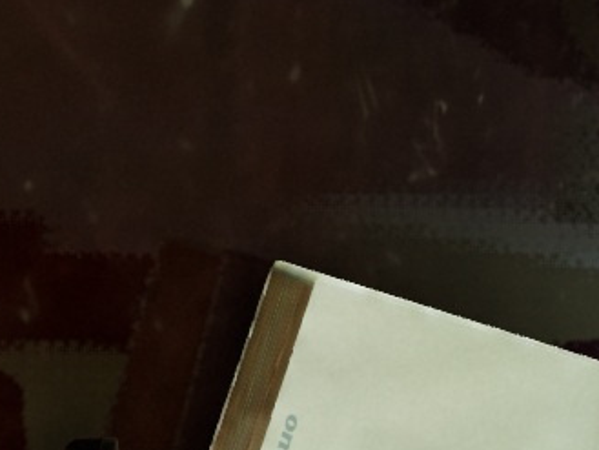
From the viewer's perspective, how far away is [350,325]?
171 millimetres

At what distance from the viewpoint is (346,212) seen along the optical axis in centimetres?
20.0

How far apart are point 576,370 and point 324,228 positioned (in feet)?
0.165

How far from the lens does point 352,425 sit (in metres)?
0.173

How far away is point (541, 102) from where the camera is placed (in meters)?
0.235

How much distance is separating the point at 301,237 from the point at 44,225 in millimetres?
53

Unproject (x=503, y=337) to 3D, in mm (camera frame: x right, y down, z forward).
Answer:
(34, 19, 185)

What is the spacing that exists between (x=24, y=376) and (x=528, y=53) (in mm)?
128

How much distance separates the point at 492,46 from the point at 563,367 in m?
0.068

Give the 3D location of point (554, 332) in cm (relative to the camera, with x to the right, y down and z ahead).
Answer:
(5.8, 2.5, 25.2)

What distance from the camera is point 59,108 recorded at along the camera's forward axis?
0.509ft

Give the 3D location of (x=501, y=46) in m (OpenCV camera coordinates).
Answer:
(0.041, -0.037, 0.223)

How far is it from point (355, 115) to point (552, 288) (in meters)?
0.078

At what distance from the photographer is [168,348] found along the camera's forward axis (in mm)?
177

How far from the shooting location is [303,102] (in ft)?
0.617

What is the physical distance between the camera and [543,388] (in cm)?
19.0

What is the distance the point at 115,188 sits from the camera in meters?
0.164

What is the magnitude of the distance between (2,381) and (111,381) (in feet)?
0.064
